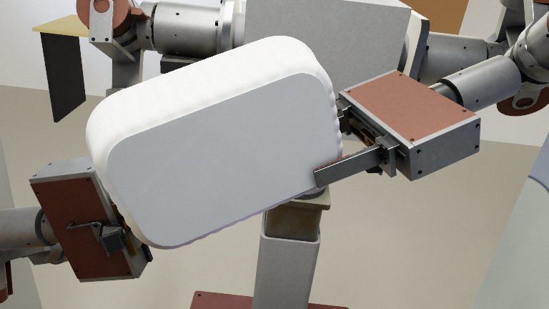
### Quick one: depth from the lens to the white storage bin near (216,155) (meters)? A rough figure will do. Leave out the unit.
0.38

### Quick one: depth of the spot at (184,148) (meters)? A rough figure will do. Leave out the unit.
0.37

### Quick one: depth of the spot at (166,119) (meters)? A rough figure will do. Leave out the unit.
0.35

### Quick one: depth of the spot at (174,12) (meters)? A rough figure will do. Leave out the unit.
0.77

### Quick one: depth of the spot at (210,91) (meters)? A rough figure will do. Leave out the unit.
0.36

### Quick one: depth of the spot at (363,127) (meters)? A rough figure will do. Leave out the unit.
0.49

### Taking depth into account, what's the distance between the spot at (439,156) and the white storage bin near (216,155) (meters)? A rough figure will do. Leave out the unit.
0.22

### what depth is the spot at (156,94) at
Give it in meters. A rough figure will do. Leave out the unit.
0.37

